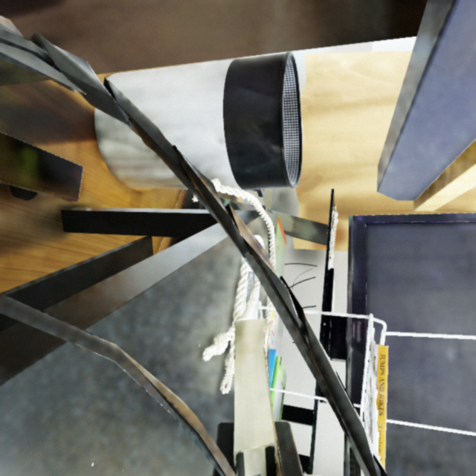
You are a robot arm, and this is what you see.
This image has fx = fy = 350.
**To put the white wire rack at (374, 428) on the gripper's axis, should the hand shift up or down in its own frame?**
down

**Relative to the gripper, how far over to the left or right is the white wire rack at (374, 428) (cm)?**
14.4 right

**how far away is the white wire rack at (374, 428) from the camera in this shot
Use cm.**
38.4

